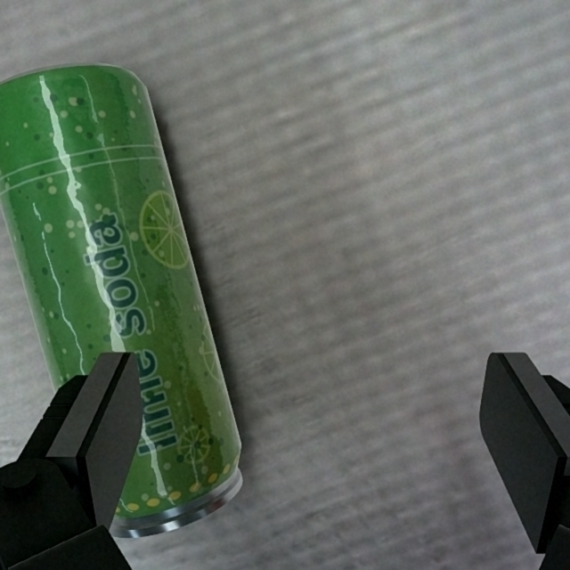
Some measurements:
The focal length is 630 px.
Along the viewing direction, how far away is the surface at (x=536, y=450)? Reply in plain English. The range from the camera to the surface at (x=536, y=450) is 11.3 centimeters.
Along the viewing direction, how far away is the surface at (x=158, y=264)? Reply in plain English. The range from the camera to the surface at (x=158, y=264) is 19.7 centimeters.
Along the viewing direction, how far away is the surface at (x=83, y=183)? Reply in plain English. The range from the camera to the surface at (x=83, y=183) is 18.6 centimeters.
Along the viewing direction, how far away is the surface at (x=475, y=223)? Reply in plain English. The range from the camera to the surface at (x=475, y=223) is 23.8 centimeters.
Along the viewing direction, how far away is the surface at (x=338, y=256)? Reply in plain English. The range from the camera to the surface at (x=338, y=256) is 24.1 centimeters.
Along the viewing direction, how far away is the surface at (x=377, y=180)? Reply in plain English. The range from the camera to the surface at (x=377, y=180) is 23.8 centimeters.
